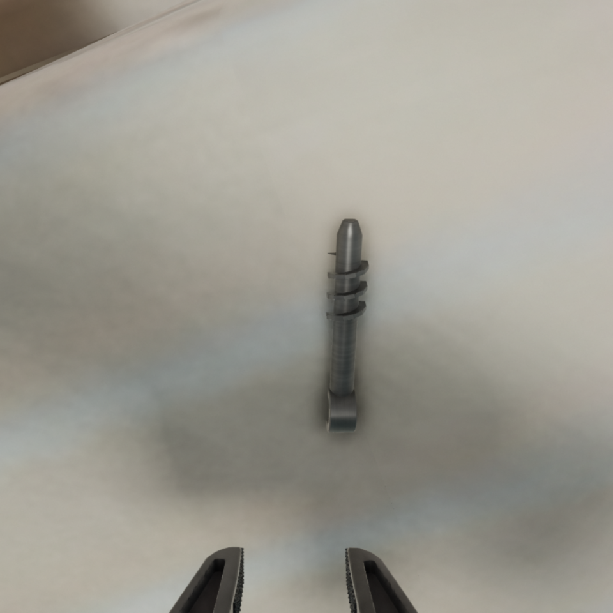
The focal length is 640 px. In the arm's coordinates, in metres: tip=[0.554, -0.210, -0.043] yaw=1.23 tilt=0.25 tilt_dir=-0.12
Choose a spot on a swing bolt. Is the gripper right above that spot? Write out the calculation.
Swing bolt: pixel (347, 315)
Spot straight below the gripper: (288, 460)
Gap right in the image ≈ 0.016 m
Gap up in the image ≈ 0.052 m
Image right, in the arm's axes = (cos(yaw), sin(yaw)) = (cos(1.23), sin(1.23)) = (0.334, 0.942)
Image up, in the arm's axes = (-sin(yaw), cos(yaw)) = (-0.942, 0.334)
Move = gap right × image right + gap up × image up = 0.016 × (0.334, 0.942) + 0.052 × (-0.942, 0.334) = (-0.044, 0.032) m
Goal = tip + move = (0.554, -0.210) + (-0.044, 0.032) = (0.510, -0.178) m
Length of the move = √((-0.044)² + 0.032²) = 0.054 m
Lined up (within 0.02 m)? 0.054 ≥ 0.02, so no
